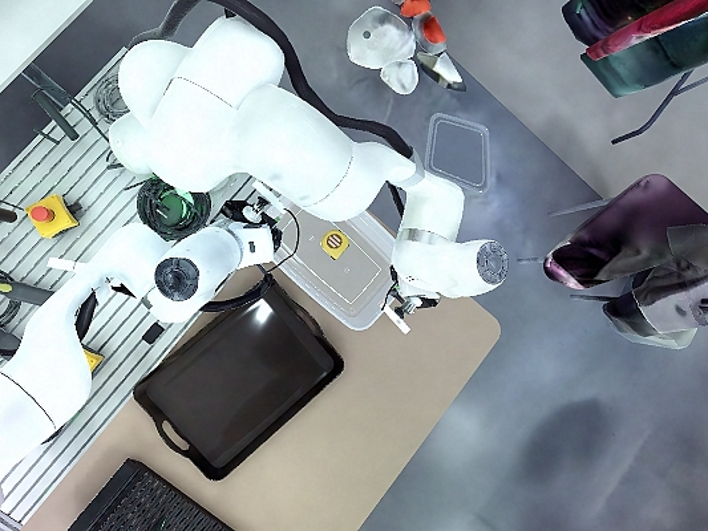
Quick check: how far is the surface at (152,511) from the dark serving tray at (254,352)? 408 millimetres
Need depth of the emergency stop button at (48,223) from the camera. 1115 millimetres
how far away is the tape measure at (331,240) from the camera in this shot 1118 millimetres
